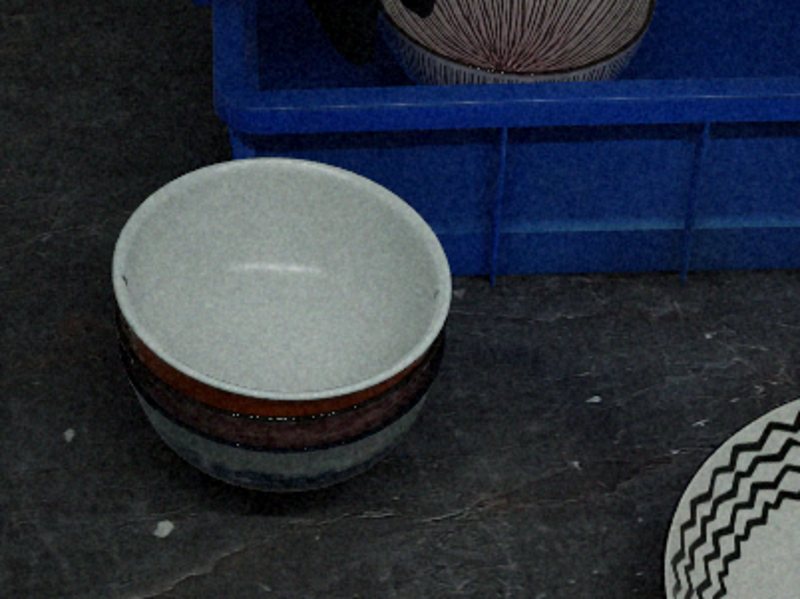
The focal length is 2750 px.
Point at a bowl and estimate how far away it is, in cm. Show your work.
Location: (251, 303)
Edges: (113, 286), (451, 286)
Span in the image = 451 - 113 = 338 px
True span: about 11.7 cm
Distance from the camera = focal length * true span / span in the image = 2750 * 11.7 / 338 = 95.2 cm
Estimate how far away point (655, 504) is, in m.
0.995
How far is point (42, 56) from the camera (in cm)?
118.5
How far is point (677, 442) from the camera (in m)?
1.017
